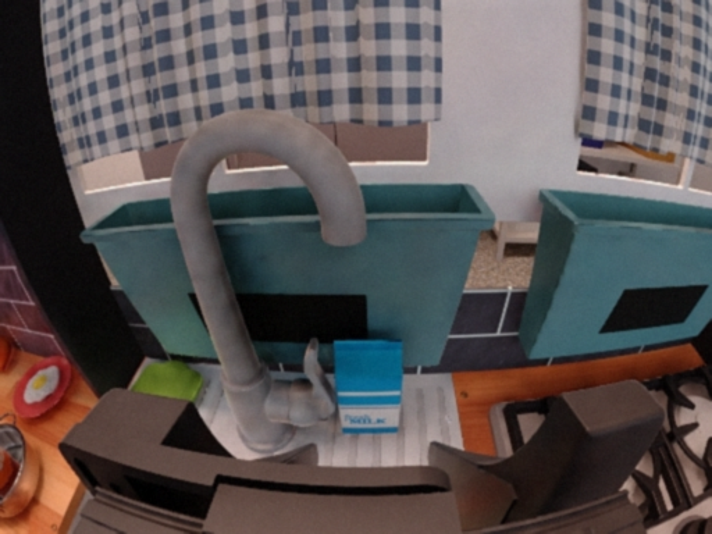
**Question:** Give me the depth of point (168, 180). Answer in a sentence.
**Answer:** Judging by eye, point (168, 180) is 21.1 centimetres from the camera.

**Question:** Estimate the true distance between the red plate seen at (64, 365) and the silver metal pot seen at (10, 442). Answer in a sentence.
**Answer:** The red plate seen at (64, 365) and the silver metal pot seen at (10, 442) sit about 12.0 centimetres from each other.

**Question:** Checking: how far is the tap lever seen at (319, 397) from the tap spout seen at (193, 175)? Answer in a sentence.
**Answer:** The real-world distance between the tap lever seen at (319, 397) and the tap spout seen at (193, 175) is approximately 15.7 centimetres.

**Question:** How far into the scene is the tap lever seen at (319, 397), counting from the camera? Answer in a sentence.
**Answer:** Relative to the camera, the tap lever seen at (319, 397) sits at a depth of 21.6 centimetres.

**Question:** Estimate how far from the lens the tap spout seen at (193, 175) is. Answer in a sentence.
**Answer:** The camera sees the tap spout seen at (193, 175) at a depth of 13.4 centimetres.

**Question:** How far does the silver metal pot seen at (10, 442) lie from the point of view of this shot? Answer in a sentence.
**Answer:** The silver metal pot seen at (10, 442) is at a depth of 18.7 centimetres.

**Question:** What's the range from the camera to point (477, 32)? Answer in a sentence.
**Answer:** The distance from the camera to point (477, 32) is 15.2 centimetres.

